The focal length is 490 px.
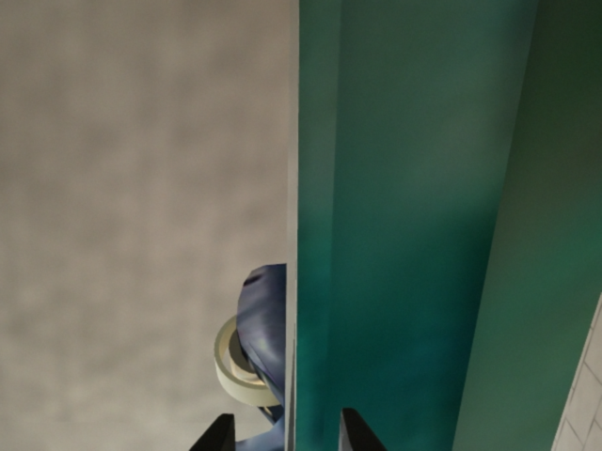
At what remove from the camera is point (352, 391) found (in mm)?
165

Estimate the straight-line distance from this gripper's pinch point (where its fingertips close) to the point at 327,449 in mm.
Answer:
75

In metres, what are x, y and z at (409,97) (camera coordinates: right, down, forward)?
(0.028, -0.033, 0.125)

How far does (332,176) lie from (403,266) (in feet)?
0.133

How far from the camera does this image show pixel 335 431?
0.173 m

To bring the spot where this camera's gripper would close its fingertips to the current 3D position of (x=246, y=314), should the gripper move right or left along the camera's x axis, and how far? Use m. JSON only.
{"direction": "left", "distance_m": 0.042}

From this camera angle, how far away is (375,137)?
0.129 meters

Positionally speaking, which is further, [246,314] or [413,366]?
[246,314]

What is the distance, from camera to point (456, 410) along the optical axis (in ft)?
0.553

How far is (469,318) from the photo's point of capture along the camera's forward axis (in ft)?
0.501

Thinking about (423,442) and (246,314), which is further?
(246,314)

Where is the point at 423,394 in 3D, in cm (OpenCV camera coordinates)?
(4.1, 5.7, 16.6)

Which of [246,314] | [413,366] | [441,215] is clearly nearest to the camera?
[441,215]

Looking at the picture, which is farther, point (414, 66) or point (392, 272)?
point (392, 272)

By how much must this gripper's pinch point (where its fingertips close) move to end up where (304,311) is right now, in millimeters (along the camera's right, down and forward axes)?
(4, -23, 28)

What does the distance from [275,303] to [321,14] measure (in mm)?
337

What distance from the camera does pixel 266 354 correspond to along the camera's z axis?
379 millimetres

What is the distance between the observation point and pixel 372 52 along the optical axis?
0.120 m

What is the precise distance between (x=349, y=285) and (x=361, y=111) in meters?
0.052

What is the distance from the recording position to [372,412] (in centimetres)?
16.9

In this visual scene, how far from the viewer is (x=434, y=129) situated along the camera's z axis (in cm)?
12.8

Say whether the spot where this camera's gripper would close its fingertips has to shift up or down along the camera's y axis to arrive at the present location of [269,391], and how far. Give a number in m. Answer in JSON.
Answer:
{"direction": "down", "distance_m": 0.079}

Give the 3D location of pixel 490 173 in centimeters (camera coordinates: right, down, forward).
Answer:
(5.1, -1.4, 13.3)

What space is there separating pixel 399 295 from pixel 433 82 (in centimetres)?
6.3

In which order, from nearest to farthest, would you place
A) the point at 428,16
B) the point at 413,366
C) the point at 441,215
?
the point at 428,16 → the point at 441,215 → the point at 413,366

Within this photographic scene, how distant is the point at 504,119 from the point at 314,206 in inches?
2.13
